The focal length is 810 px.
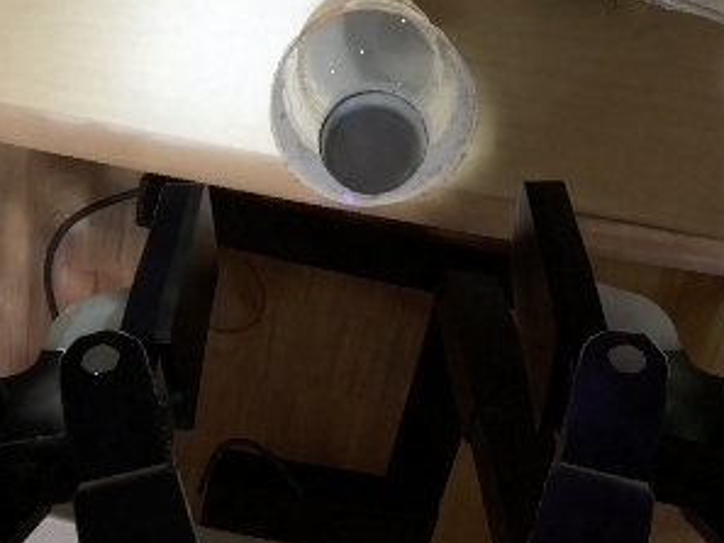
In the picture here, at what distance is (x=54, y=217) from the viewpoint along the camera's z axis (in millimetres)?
1236

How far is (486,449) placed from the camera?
77.0 centimetres

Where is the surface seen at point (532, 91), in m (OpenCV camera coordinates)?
(0.088, -0.092, 0.403)

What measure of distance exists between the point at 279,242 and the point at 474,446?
467 millimetres

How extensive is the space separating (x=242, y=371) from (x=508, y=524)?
0.755m

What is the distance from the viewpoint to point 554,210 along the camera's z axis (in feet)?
0.416

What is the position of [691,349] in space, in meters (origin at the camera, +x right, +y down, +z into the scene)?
(0.570, 0.148, 1.335)

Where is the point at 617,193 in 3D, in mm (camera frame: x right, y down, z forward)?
(139, -40, 425)

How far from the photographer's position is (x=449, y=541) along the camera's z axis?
1494 mm

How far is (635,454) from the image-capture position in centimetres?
8.8

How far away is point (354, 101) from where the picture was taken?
207mm

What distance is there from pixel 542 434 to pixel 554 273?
722mm

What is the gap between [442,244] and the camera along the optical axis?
1.160 m

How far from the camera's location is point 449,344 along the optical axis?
100.7 centimetres

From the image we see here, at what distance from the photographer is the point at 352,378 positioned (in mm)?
1347

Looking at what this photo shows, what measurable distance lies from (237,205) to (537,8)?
0.793 meters
